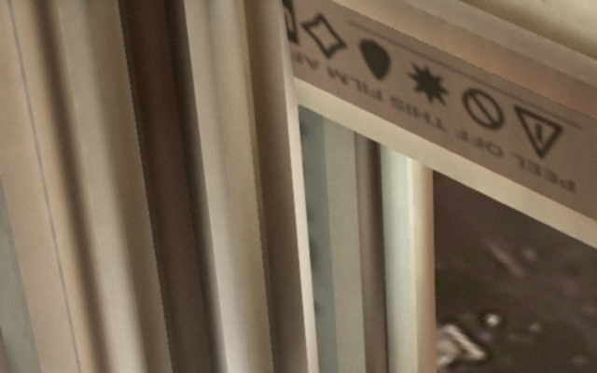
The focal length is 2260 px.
For point (50, 310) and point (408, 153), which is farther from the camera? Tell me briefly.
Looks like point (408, 153).
dist point (168, 347) to point (330, 124)? Tell me briefly.
Best guess: 0.106 m.
Let me know whether point (168, 347) is farther from the camera than 0.3 m.
yes
